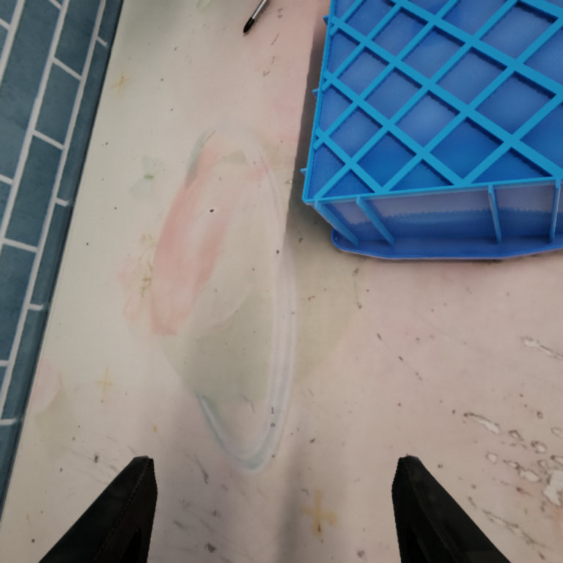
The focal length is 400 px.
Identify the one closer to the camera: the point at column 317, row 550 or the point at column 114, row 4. The point at column 317, row 550
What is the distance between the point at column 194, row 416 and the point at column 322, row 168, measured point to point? 195 millimetres
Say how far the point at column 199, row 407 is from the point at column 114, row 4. 530 millimetres
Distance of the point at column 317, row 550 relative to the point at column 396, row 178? 204 millimetres
